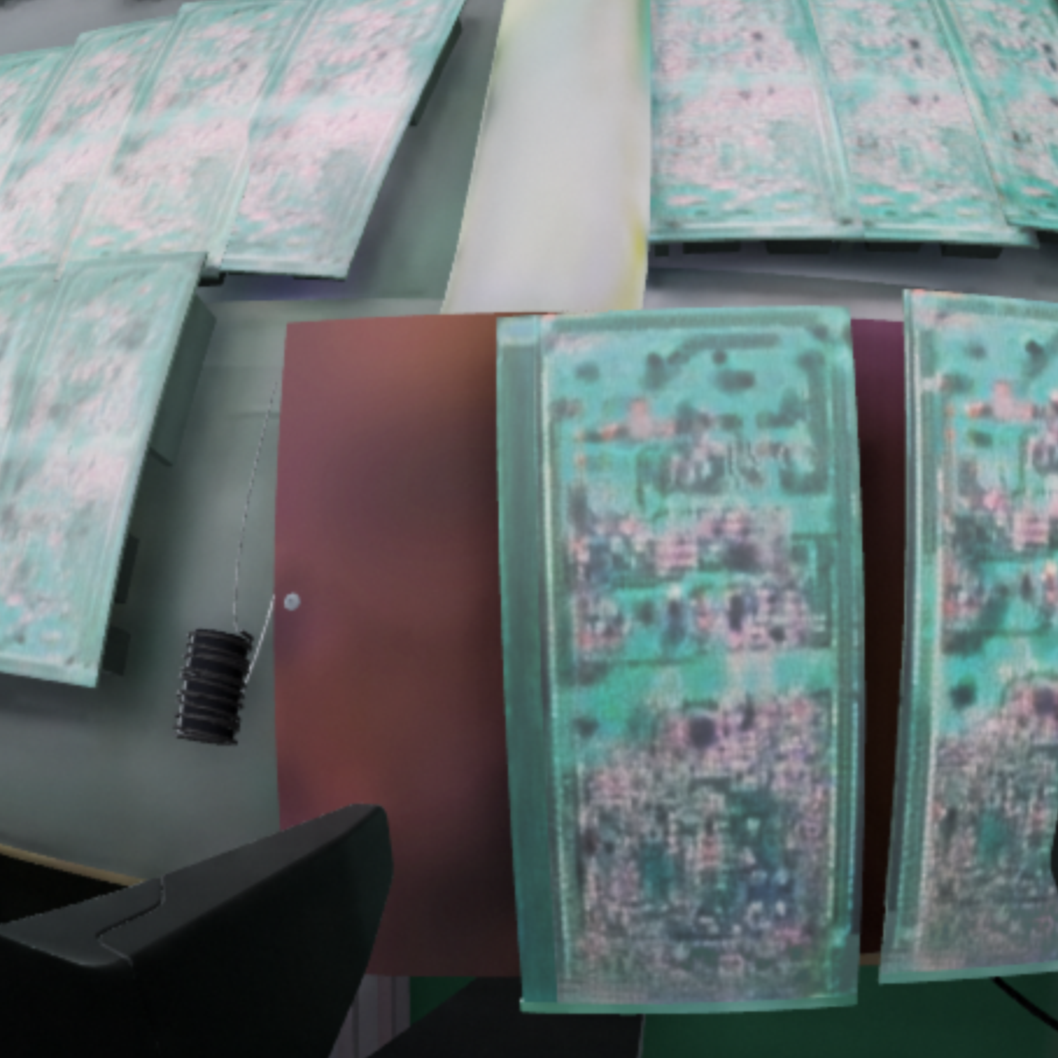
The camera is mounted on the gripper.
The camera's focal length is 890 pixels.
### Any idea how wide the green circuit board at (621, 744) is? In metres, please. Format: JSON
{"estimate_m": 0.070}

